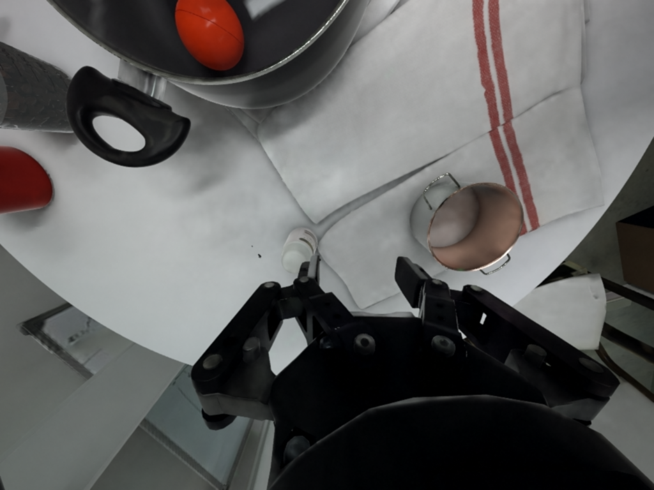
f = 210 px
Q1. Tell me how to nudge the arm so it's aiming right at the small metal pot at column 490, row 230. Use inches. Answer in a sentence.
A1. It needs 6.7 in right and 0.2 in up.

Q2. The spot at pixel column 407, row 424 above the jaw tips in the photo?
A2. No.

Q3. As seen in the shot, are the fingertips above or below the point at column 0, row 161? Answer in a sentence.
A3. In the shot, the fingertips are below the point at column 0, row 161.

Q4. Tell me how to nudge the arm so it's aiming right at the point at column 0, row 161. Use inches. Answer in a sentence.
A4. It needs 15.5 in left and 3.1 in up.

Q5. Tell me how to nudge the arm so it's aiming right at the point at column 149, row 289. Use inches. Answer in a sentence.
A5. It needs 12.0 in left and 4.3 in down.

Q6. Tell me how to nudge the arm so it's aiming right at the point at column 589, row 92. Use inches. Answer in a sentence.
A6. It needs 10.4 in right and 5.9 in up.

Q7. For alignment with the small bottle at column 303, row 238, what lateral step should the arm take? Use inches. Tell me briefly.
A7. Roughly 2.1 in left.

